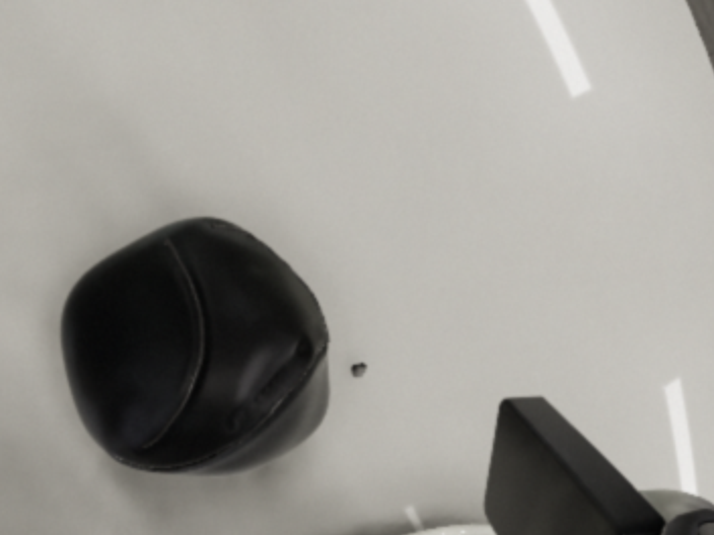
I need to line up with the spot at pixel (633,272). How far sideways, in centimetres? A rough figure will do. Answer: Best guess: 11 cm to the right.
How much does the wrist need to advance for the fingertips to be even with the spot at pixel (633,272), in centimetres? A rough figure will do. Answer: That'd be 6 cm.
